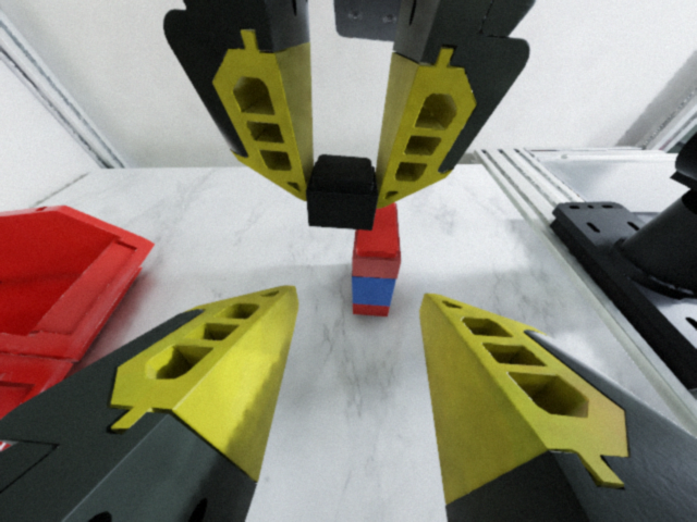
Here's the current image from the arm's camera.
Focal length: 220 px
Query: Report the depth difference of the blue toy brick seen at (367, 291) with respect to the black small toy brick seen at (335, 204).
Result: 0.070 m.
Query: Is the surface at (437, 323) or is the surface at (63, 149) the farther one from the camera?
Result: The surface at (63, 149).
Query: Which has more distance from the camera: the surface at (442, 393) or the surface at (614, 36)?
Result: The surface at (614, 36).
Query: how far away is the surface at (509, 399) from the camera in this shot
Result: 0.041 m.
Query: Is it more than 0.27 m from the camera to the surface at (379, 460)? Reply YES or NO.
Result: NO.
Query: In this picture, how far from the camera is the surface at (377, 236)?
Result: 0.146 m.
